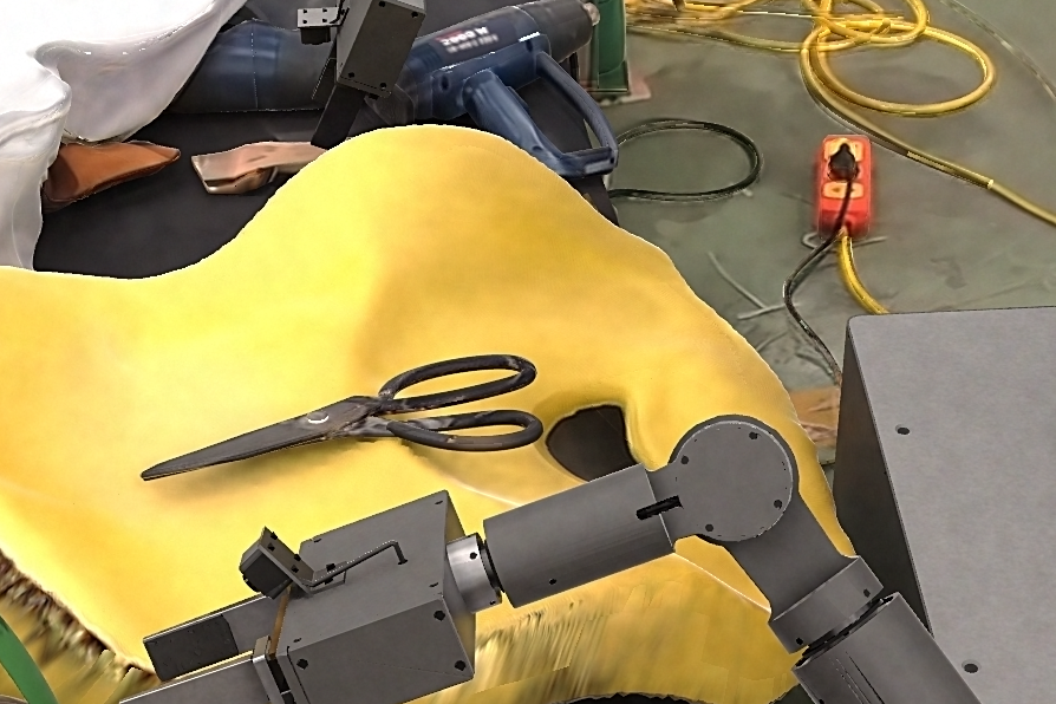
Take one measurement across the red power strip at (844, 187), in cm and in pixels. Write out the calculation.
Physical size ≈ 5.3 cm
Edge pixels: (819, 186), (870, 188)
Apparent size = √((870 − 819)² + (188 − 186)²) = 51 px
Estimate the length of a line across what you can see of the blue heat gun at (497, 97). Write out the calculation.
Physical size ≈ 17.5 cm
Edge pixels: (378, 115), (579, 86)
Apparent size = √((579 − 378)² + (115 − 86)²) = 203 px
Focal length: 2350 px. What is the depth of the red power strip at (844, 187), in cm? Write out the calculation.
Distance = focal length × physical size ÷ apparent size = 2350 × 5.3 ÷ 51 = 244.2 cm
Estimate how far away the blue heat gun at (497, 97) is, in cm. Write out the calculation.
Distance = focal length × physical size ÷ apparent size = 2350 × 17.5 ÷ 203 = 202.6 cm
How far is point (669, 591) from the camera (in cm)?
134.9
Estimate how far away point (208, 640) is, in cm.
121.1
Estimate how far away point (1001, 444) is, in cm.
171.2
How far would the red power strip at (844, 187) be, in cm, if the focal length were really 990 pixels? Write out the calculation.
Distance = focal length × physical size ÷ apparent size = 990 × 5.3 ÷ 51 = 102.9 cm
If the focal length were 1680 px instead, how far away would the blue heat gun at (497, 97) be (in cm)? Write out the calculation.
Distance = focal length × physical size ÷ apparent size = 1680 × 17.5 ÷ 203 = 144.8 cm
